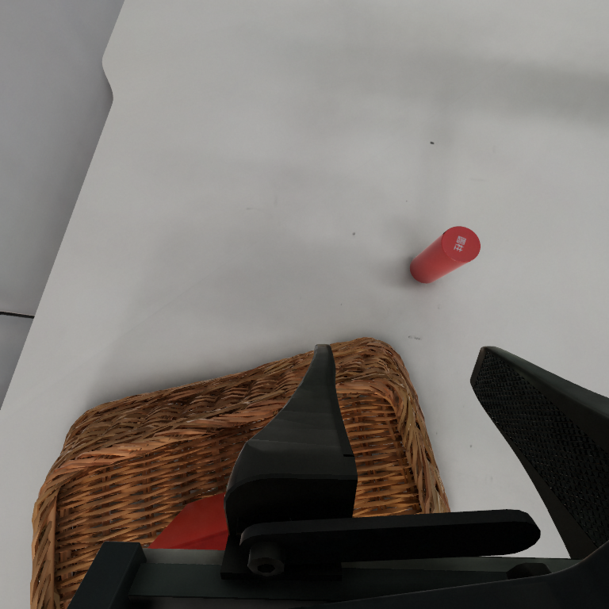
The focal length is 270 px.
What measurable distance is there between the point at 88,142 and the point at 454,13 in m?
0.449

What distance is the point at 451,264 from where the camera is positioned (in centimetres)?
20.6

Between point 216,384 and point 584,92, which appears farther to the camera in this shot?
point 584,92

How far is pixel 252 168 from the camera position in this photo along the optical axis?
0.282 metres

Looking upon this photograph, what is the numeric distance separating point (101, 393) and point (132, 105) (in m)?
0.303

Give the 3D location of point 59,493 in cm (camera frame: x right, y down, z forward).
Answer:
(-16.2, 12.5, 18.0)

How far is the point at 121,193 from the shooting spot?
279mm

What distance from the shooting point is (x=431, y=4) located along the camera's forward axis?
31.8cm

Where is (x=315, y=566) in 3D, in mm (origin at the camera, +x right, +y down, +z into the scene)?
(2, 50, 52)

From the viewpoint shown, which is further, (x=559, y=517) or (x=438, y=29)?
(x=438, y=29)

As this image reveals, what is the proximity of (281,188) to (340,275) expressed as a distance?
0.357ft

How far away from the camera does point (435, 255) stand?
212 mm

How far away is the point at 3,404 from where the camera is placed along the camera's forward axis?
24.3cm

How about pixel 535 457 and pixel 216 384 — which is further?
pixel 216 384

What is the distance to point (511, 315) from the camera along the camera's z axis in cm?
25.1

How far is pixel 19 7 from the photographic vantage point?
231 millimetres

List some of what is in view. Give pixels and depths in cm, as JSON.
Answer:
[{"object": "red cylinder", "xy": [433, 259], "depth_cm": 21.7}]

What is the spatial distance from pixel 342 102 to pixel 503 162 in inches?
7.06
